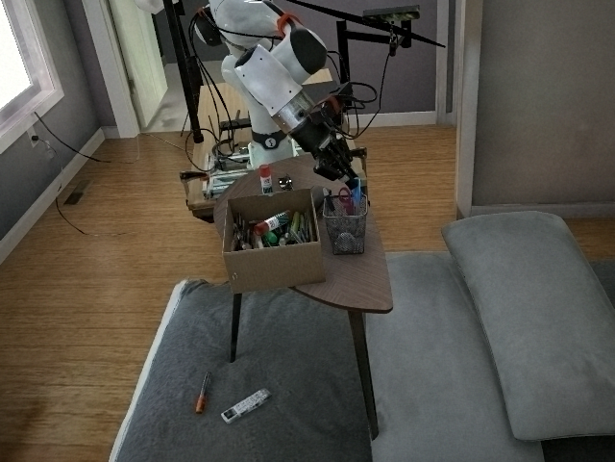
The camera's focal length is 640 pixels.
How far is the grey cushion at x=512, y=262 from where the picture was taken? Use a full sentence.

The camera's distance to the grey cushion at x=512, y=262 comes out to 1.68 metres.

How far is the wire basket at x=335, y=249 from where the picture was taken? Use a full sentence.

The camera's distance to the wire basket at x=335, y=249 comes out to 1.46 metres.

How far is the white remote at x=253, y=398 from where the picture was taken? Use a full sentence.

The camera's distance to the white remote at x=253, y=398 comes out to 1.73 metres.

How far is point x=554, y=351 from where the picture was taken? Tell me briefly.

The camera's distance to point x=554, y=351 comes out to 1.45 metres.

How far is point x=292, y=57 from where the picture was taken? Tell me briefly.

The camera's distance to point x=292, y=57 comes out to 1.33 metres.

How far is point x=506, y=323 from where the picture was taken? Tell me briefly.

The camera's distance to point x=506, y=323 comes out to 1.56 metres.

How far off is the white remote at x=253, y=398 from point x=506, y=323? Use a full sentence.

The distance from point x=506, y=323 to the white remote at x=253, y=398 is 0.70 metres.

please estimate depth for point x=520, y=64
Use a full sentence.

From where the picture was taken, point x=520, y=64 is about 2.78 metres away.

